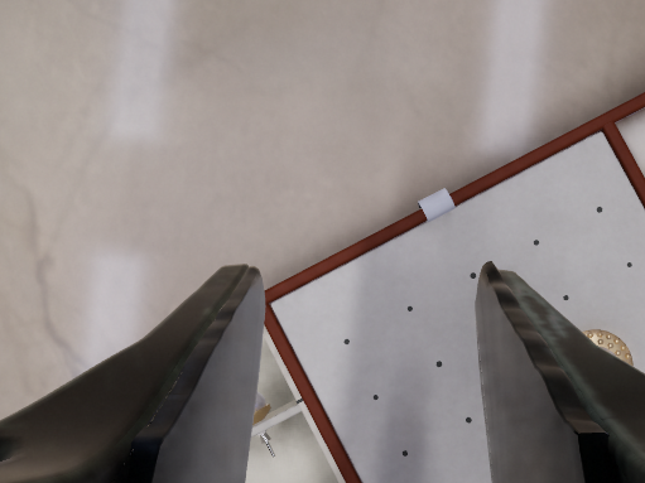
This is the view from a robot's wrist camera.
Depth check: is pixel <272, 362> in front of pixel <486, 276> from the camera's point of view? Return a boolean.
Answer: false
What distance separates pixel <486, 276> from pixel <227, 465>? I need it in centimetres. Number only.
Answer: 4.8
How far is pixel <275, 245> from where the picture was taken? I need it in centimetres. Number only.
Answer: 24.1
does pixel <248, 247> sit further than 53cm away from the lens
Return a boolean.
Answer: false
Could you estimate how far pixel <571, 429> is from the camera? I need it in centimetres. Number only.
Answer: 8.6
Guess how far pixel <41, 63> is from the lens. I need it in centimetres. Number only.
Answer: 24.7
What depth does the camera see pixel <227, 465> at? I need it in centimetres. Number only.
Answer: 12.0
